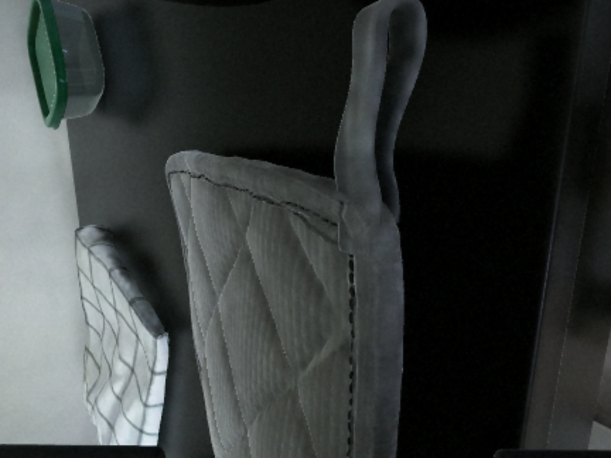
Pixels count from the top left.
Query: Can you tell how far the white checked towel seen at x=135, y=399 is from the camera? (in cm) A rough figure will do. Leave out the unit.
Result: 39
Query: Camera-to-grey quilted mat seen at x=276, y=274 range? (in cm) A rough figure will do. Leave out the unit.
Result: 13
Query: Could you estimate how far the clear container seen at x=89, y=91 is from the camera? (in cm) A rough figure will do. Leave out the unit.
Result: 36
